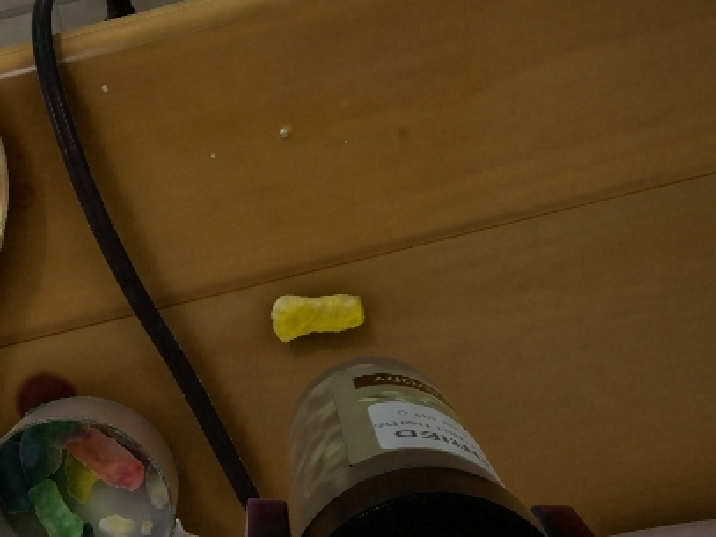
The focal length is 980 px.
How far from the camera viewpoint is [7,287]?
11.70 inches

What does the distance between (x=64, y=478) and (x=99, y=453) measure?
1.9 cm

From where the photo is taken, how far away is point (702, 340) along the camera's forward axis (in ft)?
1.049

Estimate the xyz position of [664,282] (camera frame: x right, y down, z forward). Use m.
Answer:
(0.095, 0.005, 0.316)

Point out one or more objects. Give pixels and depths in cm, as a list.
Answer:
- green sweet (41, 497): 29.6 cm
- black power cord (43, 67): 28.0 cm

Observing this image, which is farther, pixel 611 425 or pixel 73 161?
pixel 611 425

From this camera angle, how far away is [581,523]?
0.527 feet

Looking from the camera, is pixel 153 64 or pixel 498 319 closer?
pixel 153 64

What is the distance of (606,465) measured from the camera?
1.058ft

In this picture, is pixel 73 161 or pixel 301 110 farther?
pixel 301 110

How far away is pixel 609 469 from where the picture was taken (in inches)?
12.71

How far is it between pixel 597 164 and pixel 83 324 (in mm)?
166

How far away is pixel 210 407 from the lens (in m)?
0.289

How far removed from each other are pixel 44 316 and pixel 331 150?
0.103 metres

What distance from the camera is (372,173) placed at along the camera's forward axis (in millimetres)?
303

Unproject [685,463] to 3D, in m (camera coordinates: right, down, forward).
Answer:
(0.106, 0.064, 0.325)

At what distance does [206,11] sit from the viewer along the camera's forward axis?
11.60 inches

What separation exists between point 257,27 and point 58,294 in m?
0.102
